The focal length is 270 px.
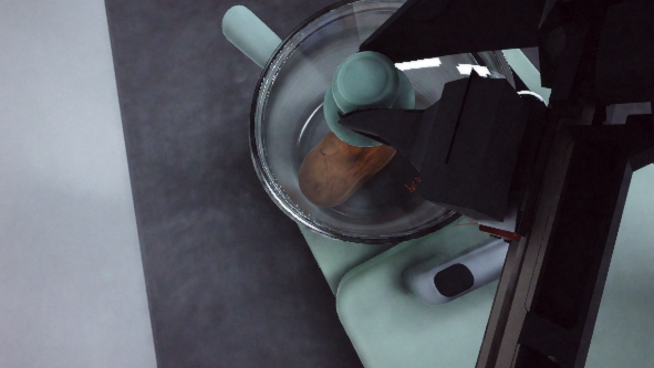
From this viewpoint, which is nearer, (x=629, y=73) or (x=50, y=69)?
(x=629, y=73)

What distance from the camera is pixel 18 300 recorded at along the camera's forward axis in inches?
9.02

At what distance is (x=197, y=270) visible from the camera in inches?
13.17

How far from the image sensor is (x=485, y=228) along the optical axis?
0.209 ft

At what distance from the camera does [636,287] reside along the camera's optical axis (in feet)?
0.605

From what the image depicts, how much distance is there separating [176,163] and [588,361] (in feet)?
1.450

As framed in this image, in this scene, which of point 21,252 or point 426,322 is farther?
point 21,252

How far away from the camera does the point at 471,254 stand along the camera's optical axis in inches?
6.67

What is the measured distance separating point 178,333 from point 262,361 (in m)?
0.115

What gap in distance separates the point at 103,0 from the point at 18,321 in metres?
0.477

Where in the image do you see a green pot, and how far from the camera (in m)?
(262, 46), 0.216 m

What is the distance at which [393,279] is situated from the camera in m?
0.210

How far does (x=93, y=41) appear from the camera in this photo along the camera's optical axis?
0.383 metres

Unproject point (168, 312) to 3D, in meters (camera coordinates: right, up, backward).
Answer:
(-0.202, -0.163, -0.335)

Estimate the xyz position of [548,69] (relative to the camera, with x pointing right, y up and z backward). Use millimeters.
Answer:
(61, 32, -75)

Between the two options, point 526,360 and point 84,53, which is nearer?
point 526,360

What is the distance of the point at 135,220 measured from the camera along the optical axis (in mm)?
369

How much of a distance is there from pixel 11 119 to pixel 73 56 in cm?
13.7
